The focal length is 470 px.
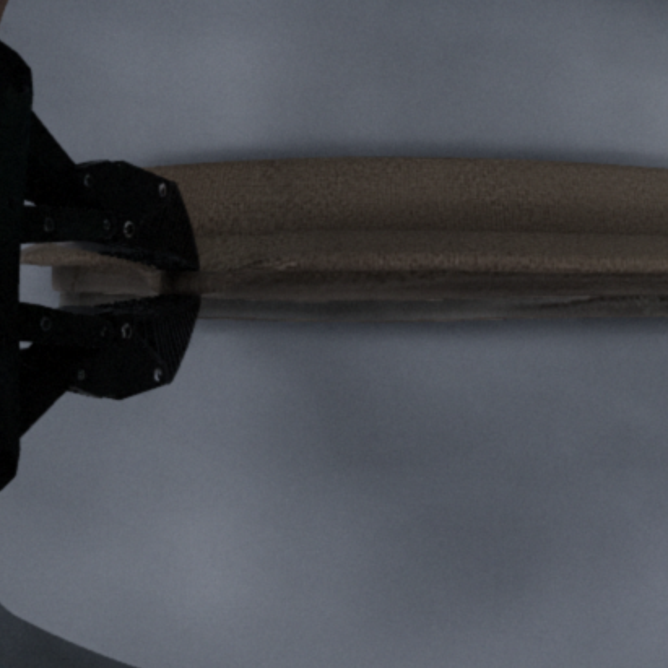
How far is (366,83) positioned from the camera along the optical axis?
0.246 metres

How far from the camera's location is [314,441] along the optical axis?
10.44 inches

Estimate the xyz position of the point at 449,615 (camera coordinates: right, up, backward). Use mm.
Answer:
(69, -183, -263)

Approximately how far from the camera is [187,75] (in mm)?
260

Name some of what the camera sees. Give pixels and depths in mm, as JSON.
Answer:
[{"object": "tan towel", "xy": [350, 236], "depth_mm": 212}]

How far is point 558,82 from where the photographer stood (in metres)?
0.229

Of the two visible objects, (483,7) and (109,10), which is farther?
(109,10)

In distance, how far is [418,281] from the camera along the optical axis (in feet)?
0.774

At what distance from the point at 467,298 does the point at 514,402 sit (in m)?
0.067

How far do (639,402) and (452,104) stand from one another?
208 millimetres

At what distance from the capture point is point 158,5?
260 mm

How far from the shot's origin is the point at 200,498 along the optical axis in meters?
0.278

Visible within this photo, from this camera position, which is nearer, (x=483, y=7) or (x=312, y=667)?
(x=483, y=7)

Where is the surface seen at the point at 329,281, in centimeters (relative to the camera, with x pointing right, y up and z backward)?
(-0.3, 2.7, -24.2)

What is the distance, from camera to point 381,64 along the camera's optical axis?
24.3 cm

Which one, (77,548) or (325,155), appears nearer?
(325,155)

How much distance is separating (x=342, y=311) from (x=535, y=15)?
0.220m

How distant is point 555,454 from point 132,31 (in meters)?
0.389
